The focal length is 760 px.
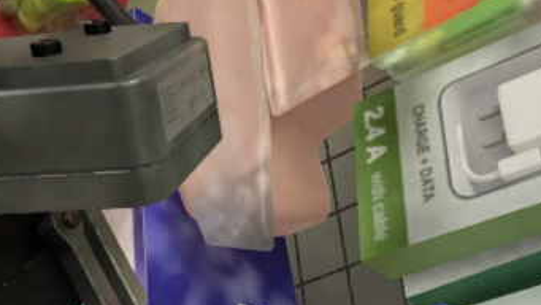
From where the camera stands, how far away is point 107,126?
13.5 cm

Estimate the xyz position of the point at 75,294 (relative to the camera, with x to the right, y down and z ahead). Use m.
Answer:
(-0.047, 0.035, 0.198)

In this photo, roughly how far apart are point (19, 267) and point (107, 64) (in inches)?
2.97

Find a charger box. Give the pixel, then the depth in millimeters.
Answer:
(465, 132), 334 millimeters

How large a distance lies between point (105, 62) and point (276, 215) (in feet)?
1.05

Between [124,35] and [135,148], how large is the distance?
3.0 centimetres

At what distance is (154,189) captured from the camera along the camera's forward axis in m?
0.14

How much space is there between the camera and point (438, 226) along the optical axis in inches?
12.69

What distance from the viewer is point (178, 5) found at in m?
0.48

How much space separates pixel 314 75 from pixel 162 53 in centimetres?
29.4

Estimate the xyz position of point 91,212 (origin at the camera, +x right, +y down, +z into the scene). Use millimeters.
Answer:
(-46, 15, 209)

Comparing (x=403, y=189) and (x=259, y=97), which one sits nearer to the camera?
(x=403, y=189)

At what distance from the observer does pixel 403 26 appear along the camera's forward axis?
1.445 ft

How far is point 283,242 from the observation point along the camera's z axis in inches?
22.14

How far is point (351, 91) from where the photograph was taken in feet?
1.59

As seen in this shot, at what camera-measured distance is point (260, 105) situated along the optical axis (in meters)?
0.44

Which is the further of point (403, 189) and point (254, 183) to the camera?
point (254, 183)
